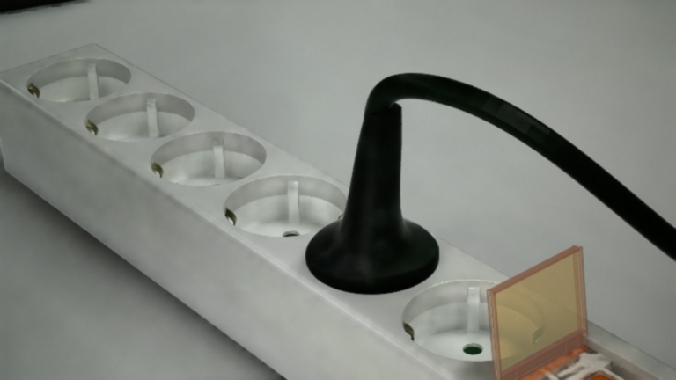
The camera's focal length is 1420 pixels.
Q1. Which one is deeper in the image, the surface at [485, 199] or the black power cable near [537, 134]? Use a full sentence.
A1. Of the black power cable near [537, 134] and the surface at [485, 199], the one sitting further away is the surface at [485, 199].

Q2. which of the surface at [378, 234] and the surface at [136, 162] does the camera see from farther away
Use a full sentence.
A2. Between the surface at [136, 162] and the surface at [378, 234], the one that lies farther from the camera is the surface at [136, 162].

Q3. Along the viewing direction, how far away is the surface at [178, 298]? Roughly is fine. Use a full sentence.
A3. The surface at [178, 298] has a depth from the camera of 47 centimetres.

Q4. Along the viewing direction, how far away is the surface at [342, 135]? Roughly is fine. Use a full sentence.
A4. The surface at [342, 135] appears at a camera distance of 57 centimetres.

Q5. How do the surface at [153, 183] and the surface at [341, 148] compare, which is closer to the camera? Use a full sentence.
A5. In the comparison between the surface at [153, 183] and the surface at [341, 148], the closer to the camera is the surface at [153, 183].

